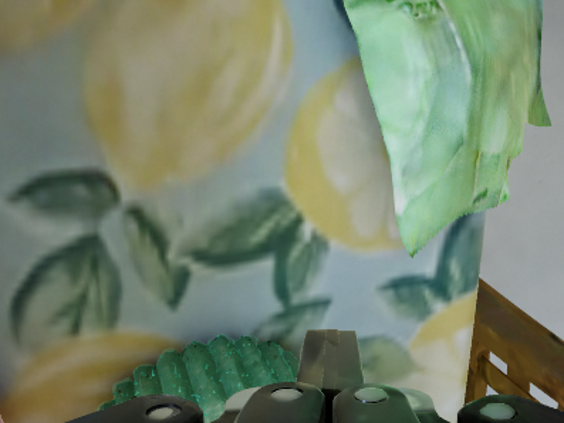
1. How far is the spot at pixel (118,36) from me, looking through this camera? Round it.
approx. 23 centimetres
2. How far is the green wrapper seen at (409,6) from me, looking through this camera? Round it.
approx. 23 centimetres
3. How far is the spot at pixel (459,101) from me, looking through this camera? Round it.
approx. 23 centimetres
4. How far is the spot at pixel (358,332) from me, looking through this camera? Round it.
approx. 30 centimetres
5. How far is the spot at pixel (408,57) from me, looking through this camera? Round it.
approx. 24 centimetres
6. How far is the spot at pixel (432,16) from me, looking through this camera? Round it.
approx. 23 centimetres
